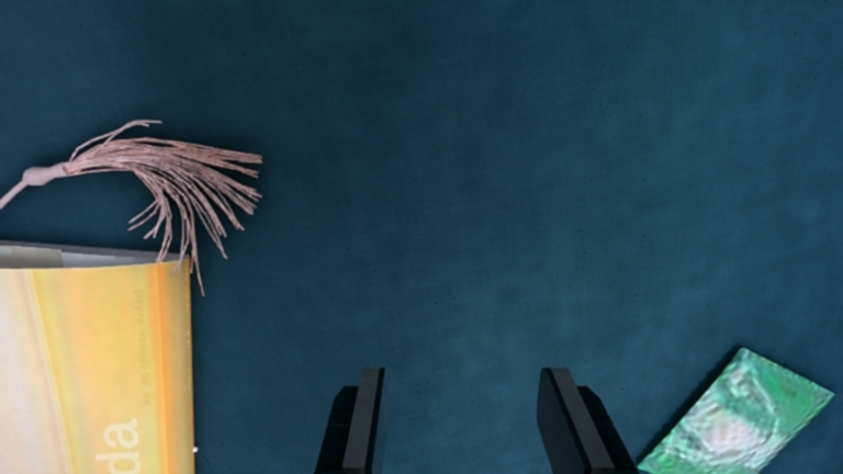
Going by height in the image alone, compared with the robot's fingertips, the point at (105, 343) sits higher.
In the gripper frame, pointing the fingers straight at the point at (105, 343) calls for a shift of 140 mm to the left and 14 mm down.
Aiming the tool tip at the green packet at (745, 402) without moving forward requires 176 mm to the right and 95 mm down.
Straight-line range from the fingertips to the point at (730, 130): 174 mm.
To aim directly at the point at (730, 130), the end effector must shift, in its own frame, up.
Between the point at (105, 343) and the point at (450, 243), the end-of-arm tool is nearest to the point at (450, 243).
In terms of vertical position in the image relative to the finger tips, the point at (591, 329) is further up.
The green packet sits 268 mm from the camera.
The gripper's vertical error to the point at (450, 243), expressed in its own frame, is 15 mm up.
